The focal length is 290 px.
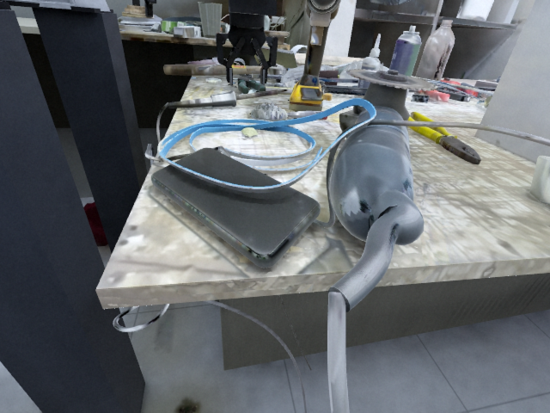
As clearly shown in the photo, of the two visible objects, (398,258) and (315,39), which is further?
(315,39)

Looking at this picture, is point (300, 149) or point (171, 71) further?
point (171, 71)

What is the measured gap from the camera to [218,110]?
1.691 ft

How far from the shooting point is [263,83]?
2.256 ft

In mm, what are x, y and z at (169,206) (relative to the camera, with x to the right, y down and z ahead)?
(-91, 0, 249)

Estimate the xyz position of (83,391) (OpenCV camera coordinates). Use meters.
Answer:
(-0.391, 0.379, 0.595)

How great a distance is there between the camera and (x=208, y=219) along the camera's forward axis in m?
0.215

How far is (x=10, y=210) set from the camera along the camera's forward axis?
0.364m

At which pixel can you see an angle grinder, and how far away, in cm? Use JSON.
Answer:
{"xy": [374, 182], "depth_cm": 18.6}

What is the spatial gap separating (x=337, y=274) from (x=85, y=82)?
84.7cm

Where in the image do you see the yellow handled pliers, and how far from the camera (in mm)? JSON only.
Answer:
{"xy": [441, 137], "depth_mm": 434}

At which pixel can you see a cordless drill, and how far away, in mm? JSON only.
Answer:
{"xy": [299, 101], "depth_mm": 534}

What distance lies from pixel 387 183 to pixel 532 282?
1.232 metres

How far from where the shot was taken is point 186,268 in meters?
0.190

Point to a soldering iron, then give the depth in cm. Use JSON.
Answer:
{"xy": [221, 101], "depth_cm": 51.7}

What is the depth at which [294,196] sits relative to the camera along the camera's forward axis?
233mm

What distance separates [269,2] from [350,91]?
0.264 m

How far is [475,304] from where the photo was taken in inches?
40.01

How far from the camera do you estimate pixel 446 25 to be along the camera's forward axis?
87.7 centimetres

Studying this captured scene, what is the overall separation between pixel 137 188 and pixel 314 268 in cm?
87.8

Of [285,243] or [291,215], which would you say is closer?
[285,243]
